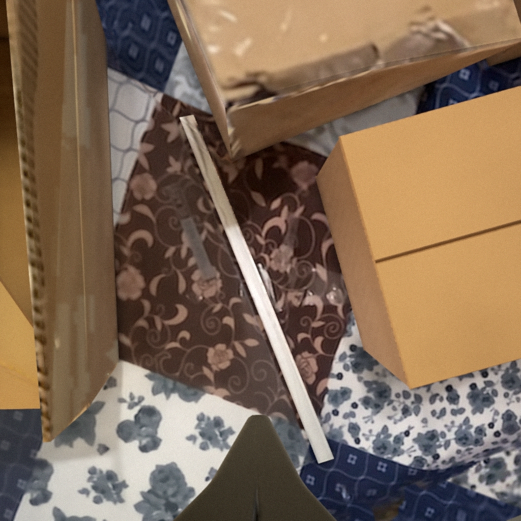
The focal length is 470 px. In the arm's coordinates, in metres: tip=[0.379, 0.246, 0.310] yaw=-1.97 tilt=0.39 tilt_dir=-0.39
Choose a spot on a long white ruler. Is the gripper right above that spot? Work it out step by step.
Long white ruler: pixel (272, 326)
Spot straight below the gripper: (262, 313)
Gap right in the image ≈ 0.009 m
Gap up in the image ≈ -0.010 m
Image right, in the arm's axes = (cos(yaw), sin(yaw)) = (cos(-1.97), sin(-1.97)) = (-0.389, -0.921)
Image up, in the arm's axes = (-sin(yaw), cos(yaw)) = (0.921, -0.389)
Move = gap right · image right + gap up · image up = 0.009 · (-0.389, -0.921) + (-0.010) · (0.921, -0.389) = (-0.013, -0.004) m
New position = tip + move = (0.379, 0.246) + (-0.013, -0.004) = (0.366, 0.242) m
Length of the move = √((-0.013)² + (-0.004)²) = 0.014 m
Lined up (within 0.02 m)? 0.014 < 0.02, so yes
